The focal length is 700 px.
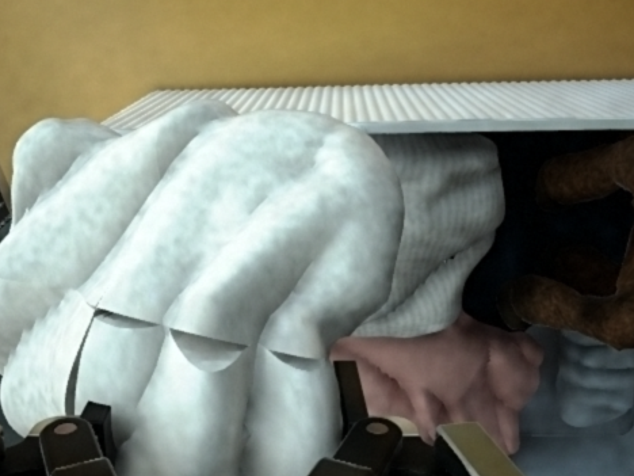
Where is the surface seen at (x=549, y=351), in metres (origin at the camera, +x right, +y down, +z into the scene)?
(0.172, 0.085, 0.531)

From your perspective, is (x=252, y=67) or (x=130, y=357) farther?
(x=252, y=67)

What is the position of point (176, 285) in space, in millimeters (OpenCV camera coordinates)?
(-39, 13, 194)

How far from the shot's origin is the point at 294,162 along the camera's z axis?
0.650 ft

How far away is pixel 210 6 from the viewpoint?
17.61 inches

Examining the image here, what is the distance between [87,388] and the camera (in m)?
0.18

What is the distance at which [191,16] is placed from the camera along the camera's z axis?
450mm

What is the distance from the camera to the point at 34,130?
0.23 m

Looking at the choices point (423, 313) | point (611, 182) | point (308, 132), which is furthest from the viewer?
point (423, 313)

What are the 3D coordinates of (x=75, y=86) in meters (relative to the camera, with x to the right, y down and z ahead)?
(-0.161, -0.101, 0.466)

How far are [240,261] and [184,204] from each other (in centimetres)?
3.2

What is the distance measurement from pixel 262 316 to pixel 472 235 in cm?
21.1

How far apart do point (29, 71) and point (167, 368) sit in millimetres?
355

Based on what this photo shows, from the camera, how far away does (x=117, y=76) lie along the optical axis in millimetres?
463

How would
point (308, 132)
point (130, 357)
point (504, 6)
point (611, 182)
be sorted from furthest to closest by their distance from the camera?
point (504, 6) > point (611, 182) > point (308, 132) > point (130, 357)

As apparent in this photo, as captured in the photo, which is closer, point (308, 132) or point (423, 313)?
point (308, 132)

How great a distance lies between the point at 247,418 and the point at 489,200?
0.22m

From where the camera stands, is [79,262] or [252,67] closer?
[79,262]

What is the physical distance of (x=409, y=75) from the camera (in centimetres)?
46.2

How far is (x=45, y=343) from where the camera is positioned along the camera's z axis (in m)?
0.21

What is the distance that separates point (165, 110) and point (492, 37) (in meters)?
0.21

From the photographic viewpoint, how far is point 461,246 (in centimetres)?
38.1

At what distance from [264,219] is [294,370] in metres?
0.04
